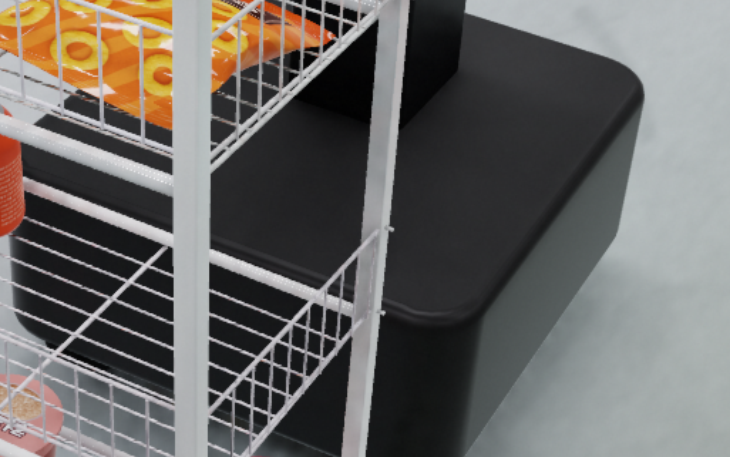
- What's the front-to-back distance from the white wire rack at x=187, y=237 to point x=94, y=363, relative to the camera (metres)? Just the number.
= 1.10
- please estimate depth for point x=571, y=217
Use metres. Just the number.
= 2.02
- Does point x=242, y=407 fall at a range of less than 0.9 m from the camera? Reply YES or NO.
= NO
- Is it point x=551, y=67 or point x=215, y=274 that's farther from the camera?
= point x=551, y=67
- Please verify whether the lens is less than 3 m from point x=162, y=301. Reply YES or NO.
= YES
